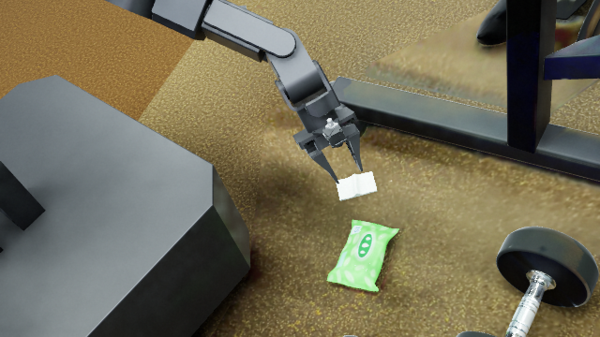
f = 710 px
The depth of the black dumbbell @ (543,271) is 1.1 m.
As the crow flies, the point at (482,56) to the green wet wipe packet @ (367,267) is 0.6 m.
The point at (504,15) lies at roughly 1.6 m from the camera.
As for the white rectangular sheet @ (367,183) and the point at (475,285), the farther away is the white rectangular sheet @ (367,183).
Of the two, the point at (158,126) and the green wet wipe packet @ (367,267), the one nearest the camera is the green wet wipe packet @ (367,267).
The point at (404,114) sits 1.4 m from the camera.
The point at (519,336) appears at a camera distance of 1.1 m.
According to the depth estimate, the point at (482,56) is 1.6 m from the camera.
